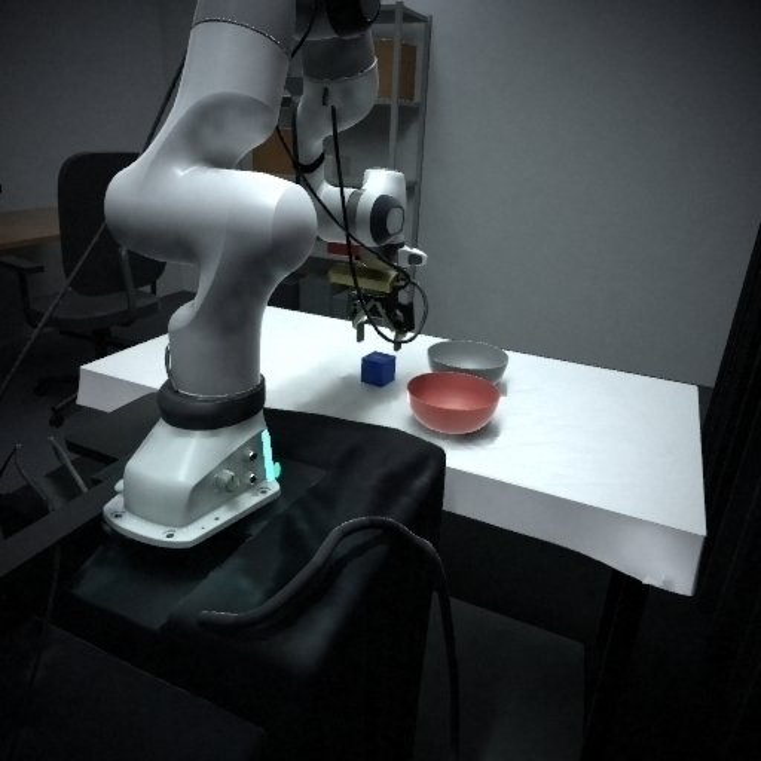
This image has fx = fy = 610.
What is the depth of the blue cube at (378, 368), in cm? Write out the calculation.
True size ≈ 7.4 cm
Endpoints: (377, 386), (379, 352)
Apparent size = sqrt((379 - 377)^2 + (386 - 352)^2) = 34 px
Depth = focal length * true size / apparent size = 610 * 7.4 / 34 = 132.8 cm
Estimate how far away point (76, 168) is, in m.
2.172
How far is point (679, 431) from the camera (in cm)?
113.7
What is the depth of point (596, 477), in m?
0.973
